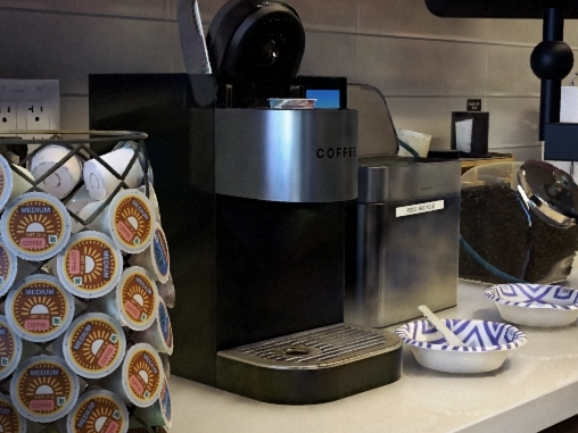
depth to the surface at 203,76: 1078 mm
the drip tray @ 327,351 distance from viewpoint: 1099 mm
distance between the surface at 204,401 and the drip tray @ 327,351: 138 mm
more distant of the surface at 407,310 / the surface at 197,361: the surface at 407,310
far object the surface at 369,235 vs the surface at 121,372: the surface at 369,235
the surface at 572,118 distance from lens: 2059 mm
